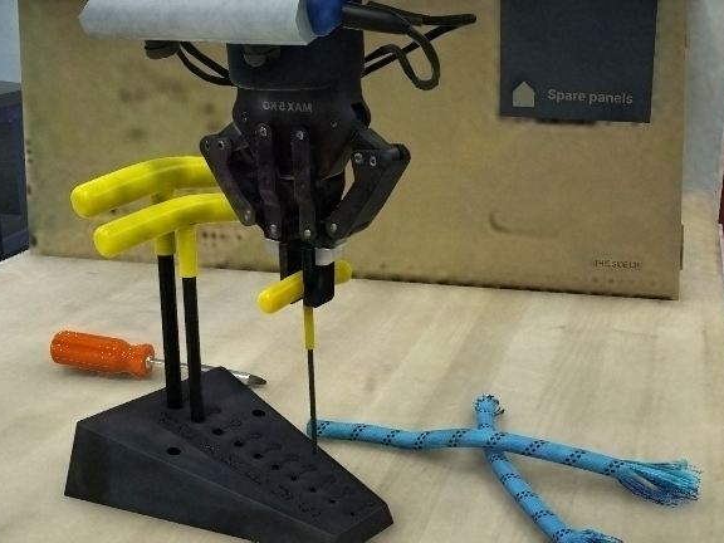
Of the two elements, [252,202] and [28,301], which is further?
[28,301]

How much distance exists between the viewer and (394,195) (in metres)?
1.133

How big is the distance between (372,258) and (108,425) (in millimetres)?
512

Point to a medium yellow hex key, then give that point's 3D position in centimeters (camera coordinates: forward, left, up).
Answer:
[120,236], at (63.1, 14.4, 2.1)

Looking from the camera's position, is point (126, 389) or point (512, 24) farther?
point (512, 24)

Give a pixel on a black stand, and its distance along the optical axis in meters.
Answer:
(157,459), 0.666 meters

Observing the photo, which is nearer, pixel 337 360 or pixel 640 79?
pixel 337 360

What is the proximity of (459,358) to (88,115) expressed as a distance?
55.0 centimetres

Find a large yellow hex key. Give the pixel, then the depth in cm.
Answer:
[169,171], 67.5 cm

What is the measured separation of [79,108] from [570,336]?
61.6cm

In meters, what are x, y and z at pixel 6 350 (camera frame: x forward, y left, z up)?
(0.965, 0.323, -0.071)

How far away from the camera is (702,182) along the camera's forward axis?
160.8 centimetres

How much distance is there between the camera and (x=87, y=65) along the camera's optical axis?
1.196 metres

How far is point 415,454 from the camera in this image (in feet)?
2.461

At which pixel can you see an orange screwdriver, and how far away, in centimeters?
(88,351), 89.2 centimeters

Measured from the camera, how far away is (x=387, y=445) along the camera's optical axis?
0.761m

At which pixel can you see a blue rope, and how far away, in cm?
(544, 519), 63.7 cm

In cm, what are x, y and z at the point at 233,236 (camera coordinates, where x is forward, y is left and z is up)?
(120.1, 14.6, 3.9)

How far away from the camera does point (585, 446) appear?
29.86 inches

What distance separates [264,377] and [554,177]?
385 millimetres

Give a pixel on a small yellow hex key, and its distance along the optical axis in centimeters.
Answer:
(280, 292), 59.5 centimeters

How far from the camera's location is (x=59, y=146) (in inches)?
48.55

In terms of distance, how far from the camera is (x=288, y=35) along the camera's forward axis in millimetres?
466
